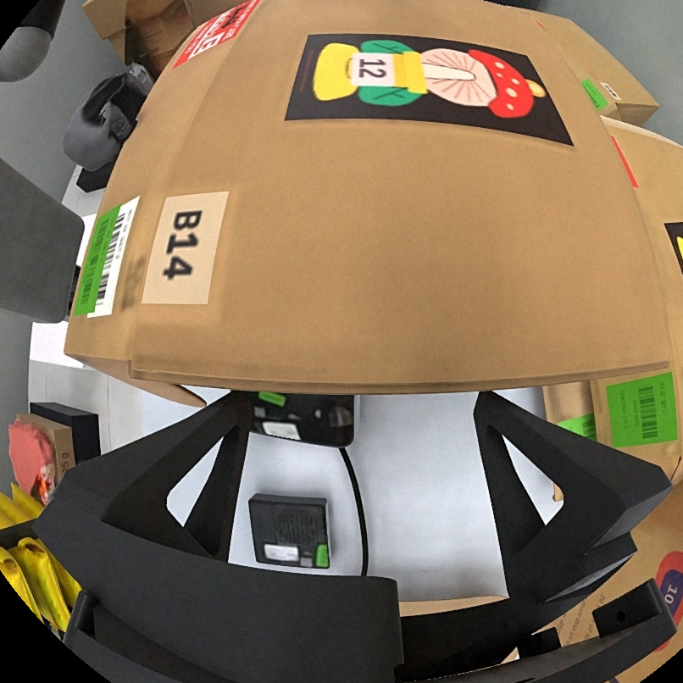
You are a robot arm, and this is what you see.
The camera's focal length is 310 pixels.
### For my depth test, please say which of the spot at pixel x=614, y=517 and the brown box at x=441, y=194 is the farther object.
The brown box at x=441, y=194 lies farther out.

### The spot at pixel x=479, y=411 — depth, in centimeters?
Somewhere near 11.2 centimeters.

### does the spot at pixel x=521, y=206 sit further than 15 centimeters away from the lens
no

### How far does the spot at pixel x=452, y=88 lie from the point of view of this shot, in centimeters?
About 9.8 centimeters.

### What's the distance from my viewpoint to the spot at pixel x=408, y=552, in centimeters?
Its depth is about 25.7 centimeters.

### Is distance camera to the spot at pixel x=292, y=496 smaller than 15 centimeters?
no

